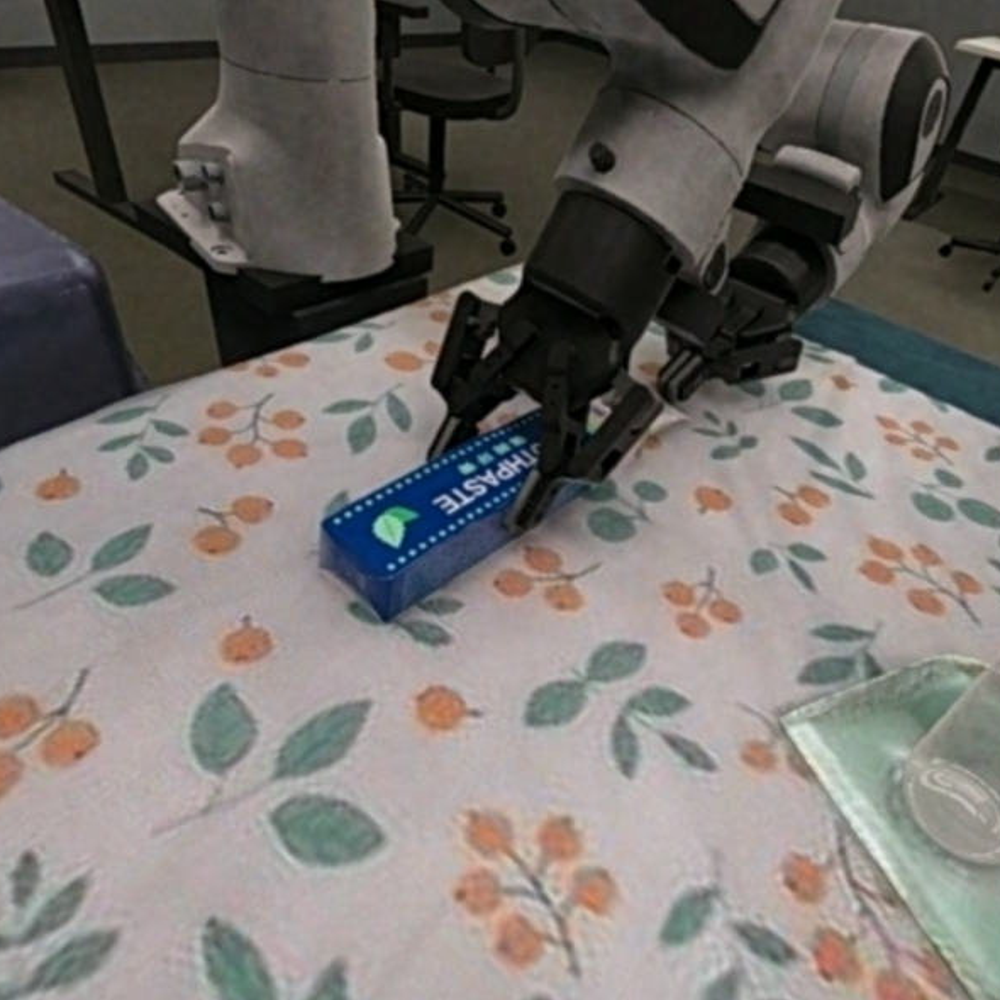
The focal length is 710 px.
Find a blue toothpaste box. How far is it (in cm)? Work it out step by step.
Location: (441, 495)
Opposite edges: (417, 468), (477, 562)
Size in the image = √((477 - 417)² + (562 - 468)²) = 112 px
Real size ≈ 6.1 cm
Distance = focal length · real size / size in the image = 710 · 6.1 / 112 = 38.7 cm
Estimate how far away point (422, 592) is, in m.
0.370
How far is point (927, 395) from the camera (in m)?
0.639
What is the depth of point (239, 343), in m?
0.659
